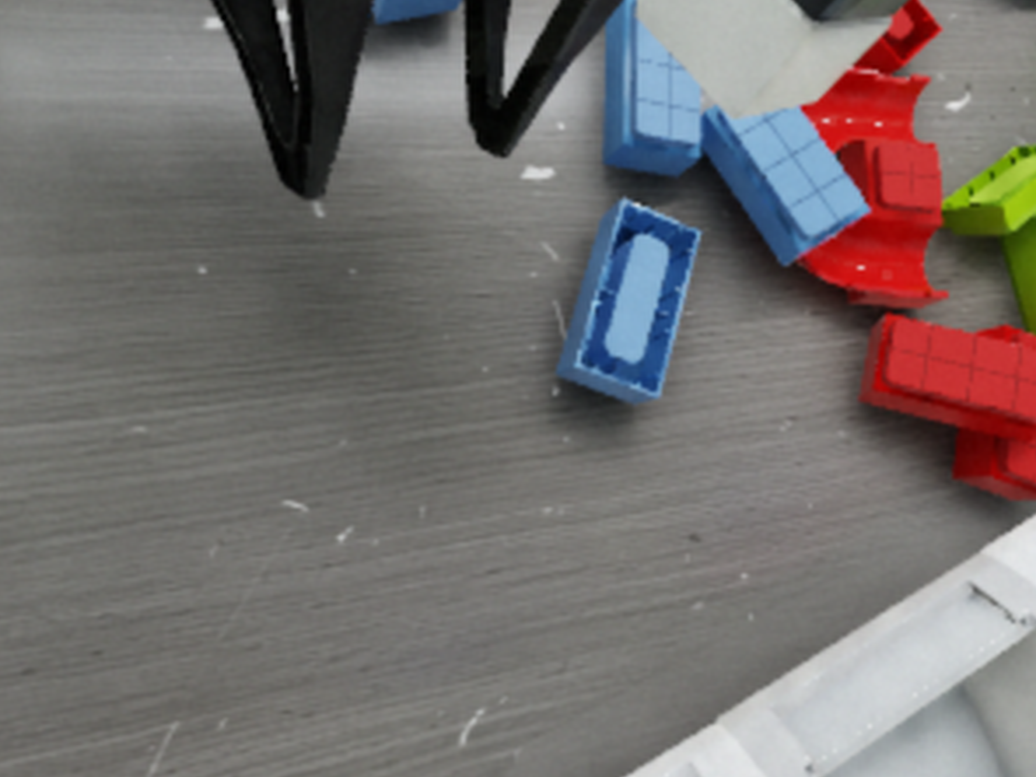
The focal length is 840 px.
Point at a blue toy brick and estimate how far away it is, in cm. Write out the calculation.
Location: (638, 302)
Endpoints: (605, 391), (657, 213)
Size in pixels = √((657 − 605)² + (391 − 213)²) = 185 px
Physical size ≈ 6.7 cm
Distance from the camera = focal length × physical size ÷ size in pixels = 840 × 6.7 ÷ 185 = 30.4 cm
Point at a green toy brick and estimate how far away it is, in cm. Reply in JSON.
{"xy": [971, 211], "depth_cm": 35.0}
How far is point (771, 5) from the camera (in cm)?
12.5
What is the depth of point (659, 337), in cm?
29.8
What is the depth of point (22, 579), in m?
0.238
